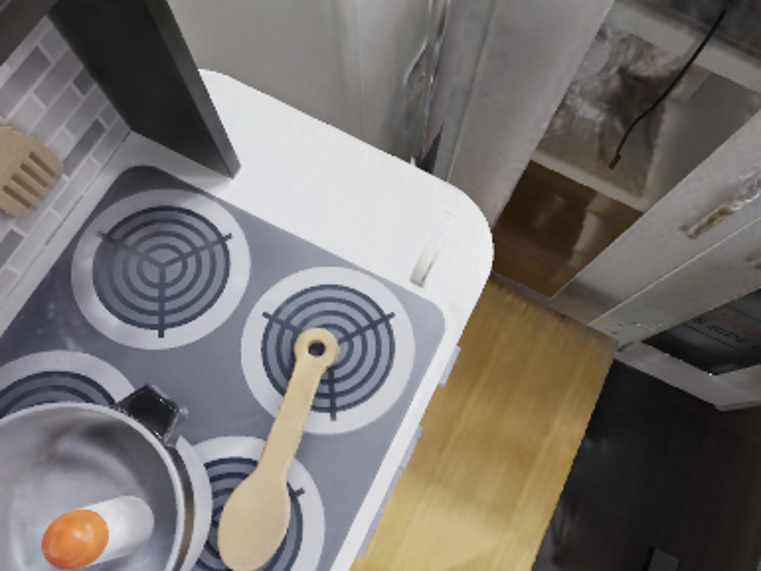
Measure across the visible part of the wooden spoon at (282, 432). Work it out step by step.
True span: about 15.8 cm
Edge pixels: (237, 570), (318, 327)
Apparent span = sqrt((318 - 237)^2 + (570 - 327)^2) = 256 px
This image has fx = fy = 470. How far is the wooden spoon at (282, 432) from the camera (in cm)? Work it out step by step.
Depth = focal length * true span / apparent span = 470 * 15.8 / 256 = 29.0 cm
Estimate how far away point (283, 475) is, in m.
0.295
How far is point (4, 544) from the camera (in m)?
0.273
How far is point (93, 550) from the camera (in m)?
0.235
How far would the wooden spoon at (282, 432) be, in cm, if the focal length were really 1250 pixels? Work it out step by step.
Depth = focal length * true span / apparent span = 1250 * 15.8 / 256 = 77.1 cm
